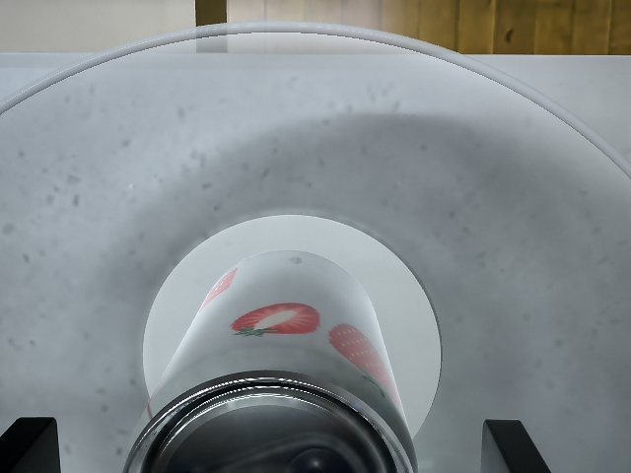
* **the point at (14, 0) lateral offset relative to the gripper:** 0.152 m left
* **hand-frame displacement to the point at (315, 311):** 0.009 m right, then 0.024 m up, then 0.011 m forward
* **lateral correction for the point at (237, 279):** 0.013 m left
